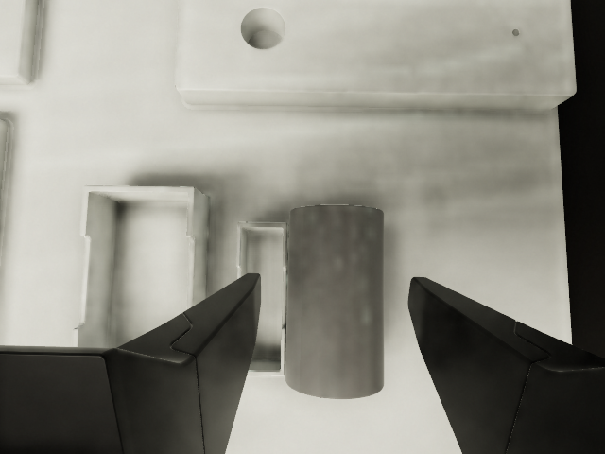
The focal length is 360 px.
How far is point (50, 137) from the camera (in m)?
0.145
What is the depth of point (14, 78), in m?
0.141
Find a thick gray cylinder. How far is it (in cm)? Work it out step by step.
Position in the image: (336, 353)
Edges: (334, 204), (334, 398)
Apparent size = 398 - 204 = 194 px
True size ≈ 5.7 cm
Distance from the camera = focal length · true size / apparent size = 360 · 5.7 / 194 = 10.6 cm
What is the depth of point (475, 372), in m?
0.075
